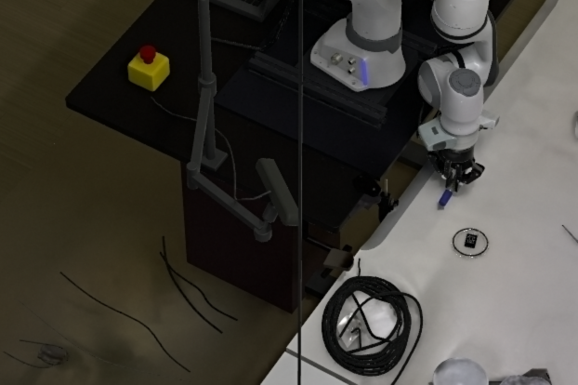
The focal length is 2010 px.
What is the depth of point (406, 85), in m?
4.73
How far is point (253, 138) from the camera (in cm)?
465.1
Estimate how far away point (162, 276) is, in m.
5.39
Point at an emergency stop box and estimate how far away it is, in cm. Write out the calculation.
Location: (152, 74)
Edges: (136, 84), (161, 53)
Size in the image = sqrt((161 - 136)^2 + (84 - 53)^2) = 40 px
Physical size: about 9.3 cm
Distance = focal length * physical size / size in the image = 2010 * 9.3 / 40 = 467.3 cm
